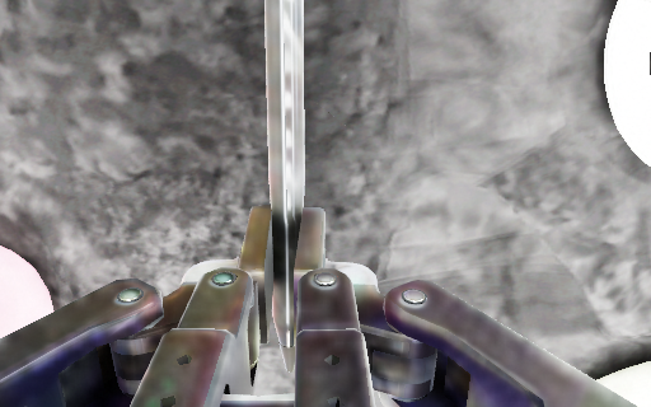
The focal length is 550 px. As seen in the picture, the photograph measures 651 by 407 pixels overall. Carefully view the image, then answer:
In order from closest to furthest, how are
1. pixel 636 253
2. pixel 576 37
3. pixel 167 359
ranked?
pixel 167 359, pixel 576 37, pixel 636 253

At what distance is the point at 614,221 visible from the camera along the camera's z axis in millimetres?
205

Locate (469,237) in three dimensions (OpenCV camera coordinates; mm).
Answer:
(55, 13, 209)

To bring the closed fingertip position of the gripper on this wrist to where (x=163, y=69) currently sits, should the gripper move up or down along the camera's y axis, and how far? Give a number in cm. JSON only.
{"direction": "up", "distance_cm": 5.7}

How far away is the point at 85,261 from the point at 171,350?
0.148m

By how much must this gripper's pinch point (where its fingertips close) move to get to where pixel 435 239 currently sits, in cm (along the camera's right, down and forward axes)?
(5.3, 0.4, 4.9)

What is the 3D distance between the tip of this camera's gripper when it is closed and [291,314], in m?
0.023

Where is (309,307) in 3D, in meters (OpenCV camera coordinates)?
(-0.003, 0.020, 0.106)

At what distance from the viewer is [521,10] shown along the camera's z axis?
7.27 inches

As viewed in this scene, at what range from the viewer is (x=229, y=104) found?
198 mm

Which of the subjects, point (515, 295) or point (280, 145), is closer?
point (280, 145)

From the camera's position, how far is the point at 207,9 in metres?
0.188

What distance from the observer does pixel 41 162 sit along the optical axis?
20.7 cm

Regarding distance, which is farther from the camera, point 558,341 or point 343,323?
point 558,341

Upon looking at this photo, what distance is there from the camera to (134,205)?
21.0 cm

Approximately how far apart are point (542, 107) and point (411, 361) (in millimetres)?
123

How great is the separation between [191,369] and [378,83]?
13.5 cm

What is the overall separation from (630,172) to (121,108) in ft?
0.613

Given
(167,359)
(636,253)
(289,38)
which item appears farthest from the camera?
(636,253)

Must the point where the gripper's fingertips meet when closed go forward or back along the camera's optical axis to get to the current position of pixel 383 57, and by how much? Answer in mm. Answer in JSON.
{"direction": "forward", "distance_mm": 30}

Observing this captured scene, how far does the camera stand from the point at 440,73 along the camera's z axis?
19.2 centimetres

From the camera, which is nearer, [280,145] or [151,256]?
[280,145]

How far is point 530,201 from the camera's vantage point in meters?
0.204

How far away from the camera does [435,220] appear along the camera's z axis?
0.208m

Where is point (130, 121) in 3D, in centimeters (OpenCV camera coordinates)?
(-7.2, -3.0, 20.1)

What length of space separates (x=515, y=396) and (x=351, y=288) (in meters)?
0.038
